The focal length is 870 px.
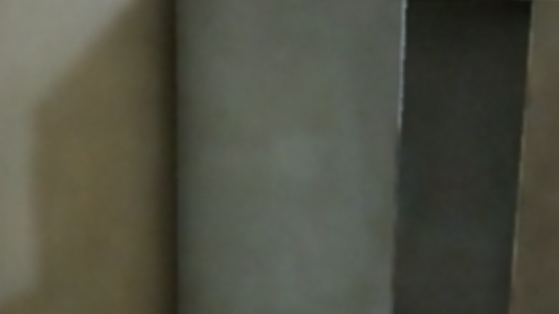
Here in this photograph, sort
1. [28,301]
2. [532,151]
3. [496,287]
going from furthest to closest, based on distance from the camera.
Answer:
[496,287], [28,301], [532,151]

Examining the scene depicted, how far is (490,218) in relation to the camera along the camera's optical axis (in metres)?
0.216

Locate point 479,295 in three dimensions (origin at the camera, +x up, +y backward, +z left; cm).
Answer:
(-3.6, -22.1, -5.1)

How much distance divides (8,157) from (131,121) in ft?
0.089

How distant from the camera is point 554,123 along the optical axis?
0.127 meters

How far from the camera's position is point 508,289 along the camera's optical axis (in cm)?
21.6

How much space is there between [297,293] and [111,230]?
3.7 centimetres

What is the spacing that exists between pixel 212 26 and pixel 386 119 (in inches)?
1.59

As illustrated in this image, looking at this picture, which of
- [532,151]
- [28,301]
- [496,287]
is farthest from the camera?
[496,287]

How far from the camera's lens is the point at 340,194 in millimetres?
150

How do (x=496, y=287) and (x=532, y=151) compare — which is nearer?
(x=532, y=151)

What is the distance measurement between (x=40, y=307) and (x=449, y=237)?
11.1 centimetres

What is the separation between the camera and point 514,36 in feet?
0.672

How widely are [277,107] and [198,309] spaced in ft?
0.152

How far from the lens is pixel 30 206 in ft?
0.491

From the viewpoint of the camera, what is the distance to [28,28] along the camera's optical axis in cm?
14.5

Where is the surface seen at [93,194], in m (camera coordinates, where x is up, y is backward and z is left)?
(-0.007, -0.160, 0.034)

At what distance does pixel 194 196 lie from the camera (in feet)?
0.563

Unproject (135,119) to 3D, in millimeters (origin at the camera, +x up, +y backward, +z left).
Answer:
(7, -166, 27)

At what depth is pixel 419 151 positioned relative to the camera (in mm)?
226

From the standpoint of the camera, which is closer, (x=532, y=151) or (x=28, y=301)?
(x=532, y=151)

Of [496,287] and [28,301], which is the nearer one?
[28,301]
